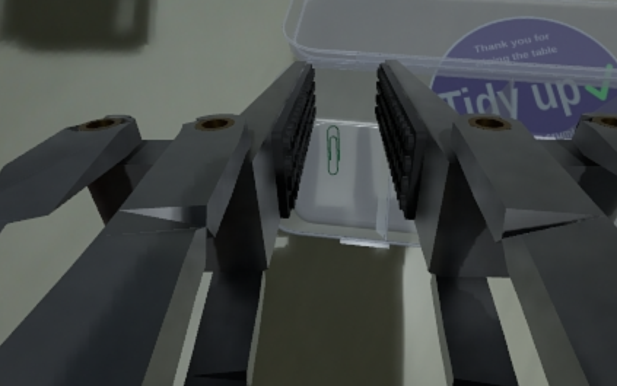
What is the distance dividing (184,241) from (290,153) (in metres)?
0.046

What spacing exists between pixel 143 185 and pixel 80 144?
0.062 ft

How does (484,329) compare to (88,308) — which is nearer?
(88,308)

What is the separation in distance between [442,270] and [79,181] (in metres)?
0.056

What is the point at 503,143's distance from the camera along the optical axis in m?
0.041

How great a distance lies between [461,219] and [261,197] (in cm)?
3.3

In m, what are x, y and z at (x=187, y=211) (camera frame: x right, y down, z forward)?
(-0.011, 0.002, 0.032)

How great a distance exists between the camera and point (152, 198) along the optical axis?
0.034 m

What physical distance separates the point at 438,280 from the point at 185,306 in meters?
0.046

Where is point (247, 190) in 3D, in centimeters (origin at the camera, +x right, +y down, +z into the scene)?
(-0.9, -0.1, 5.3)

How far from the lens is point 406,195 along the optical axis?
7.0 cm

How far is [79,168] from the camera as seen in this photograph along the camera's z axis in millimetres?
44

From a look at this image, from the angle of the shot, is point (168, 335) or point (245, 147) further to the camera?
point (245, 147)

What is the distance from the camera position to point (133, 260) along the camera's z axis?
0.086ft

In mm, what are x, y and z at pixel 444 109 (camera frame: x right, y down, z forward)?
(29, -18, 69)

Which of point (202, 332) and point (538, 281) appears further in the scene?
point (202, 332)

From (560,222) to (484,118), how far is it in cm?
2.6

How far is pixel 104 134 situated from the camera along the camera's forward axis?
50mm

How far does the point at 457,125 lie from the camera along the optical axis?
47mm

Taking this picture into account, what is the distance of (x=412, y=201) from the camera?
2.67 inches

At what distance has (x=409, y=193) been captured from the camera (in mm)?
67
